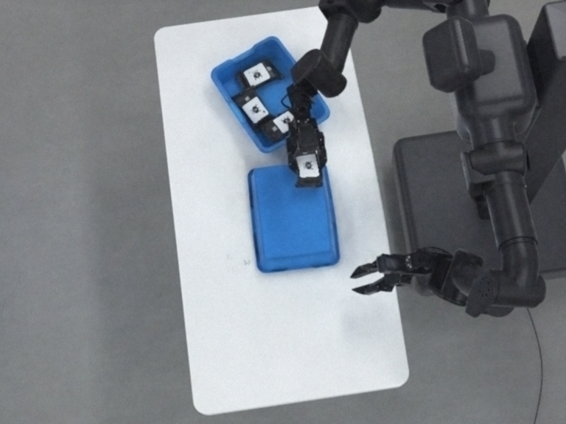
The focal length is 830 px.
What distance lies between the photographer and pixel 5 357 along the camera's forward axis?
3.063 m

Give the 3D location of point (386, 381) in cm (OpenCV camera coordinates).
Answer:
(28.3, 46.4, 226.0)

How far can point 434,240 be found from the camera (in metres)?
2.900

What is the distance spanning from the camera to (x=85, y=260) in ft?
10.384

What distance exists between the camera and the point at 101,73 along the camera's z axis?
339.8 centimetres

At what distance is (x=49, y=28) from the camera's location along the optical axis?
3.468 m

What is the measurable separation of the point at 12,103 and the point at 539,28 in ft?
7.401

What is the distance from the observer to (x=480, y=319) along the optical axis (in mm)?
3056

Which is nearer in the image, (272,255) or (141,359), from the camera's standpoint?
(272,255)

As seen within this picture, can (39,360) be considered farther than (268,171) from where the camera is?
Yes

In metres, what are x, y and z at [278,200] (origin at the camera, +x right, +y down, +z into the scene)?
(-0.013, -0.032, 2.338)

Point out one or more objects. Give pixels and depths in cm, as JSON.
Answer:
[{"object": "blue bin", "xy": [303, 229], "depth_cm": 231.2}, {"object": "black package", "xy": [259, 113], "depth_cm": 246.3}]

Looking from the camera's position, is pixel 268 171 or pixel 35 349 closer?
pixel 268 171

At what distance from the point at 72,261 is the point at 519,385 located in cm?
172.1

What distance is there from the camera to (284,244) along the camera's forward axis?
7.546ft

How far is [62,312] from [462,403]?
1510 millimetres

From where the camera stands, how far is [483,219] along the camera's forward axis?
9.525ft

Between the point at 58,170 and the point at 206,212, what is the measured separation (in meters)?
1.098
